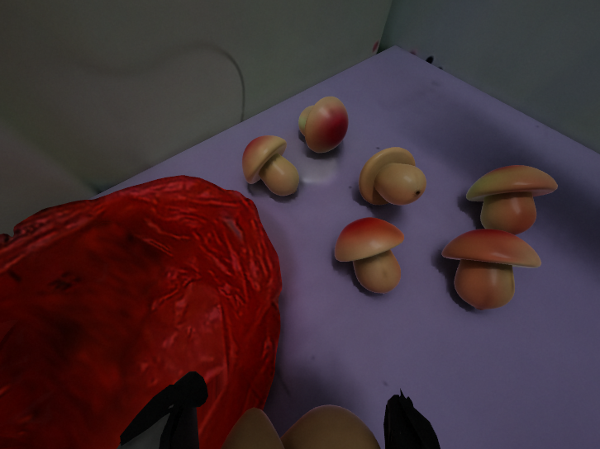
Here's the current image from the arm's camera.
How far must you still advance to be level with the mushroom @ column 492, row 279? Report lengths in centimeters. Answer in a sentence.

The fingertips would draw even with the mushroom @ column 492, row 279 after a forward move of 8.0 centimeters.

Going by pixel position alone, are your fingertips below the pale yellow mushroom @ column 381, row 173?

Yes.

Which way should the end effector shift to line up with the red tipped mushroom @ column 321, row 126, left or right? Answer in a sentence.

Aligning the TCP with the red tipped mushroom @ column 321, row 126 requires a shift to the right.

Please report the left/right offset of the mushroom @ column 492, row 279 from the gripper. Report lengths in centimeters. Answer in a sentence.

The off-center distance of the mushroom @ column 492, row 279 from the gripper centerline is 18.4 centimeters right.

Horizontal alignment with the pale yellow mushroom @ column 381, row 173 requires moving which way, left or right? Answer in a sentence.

Relative to my fingers, the pale yellow mushroom @ column 381, row 173 is on my right.

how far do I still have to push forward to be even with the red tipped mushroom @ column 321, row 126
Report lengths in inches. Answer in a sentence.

Looking down the gripper's axis, the fingertips are behind the red tipped mushroom @ column 321, row 126 by 6.9 inches.

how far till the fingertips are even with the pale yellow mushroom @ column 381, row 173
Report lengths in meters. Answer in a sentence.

The approach depth from the fingertips to the pale yellow mushroom @ column 381, row 173 is about 0.139 meters.

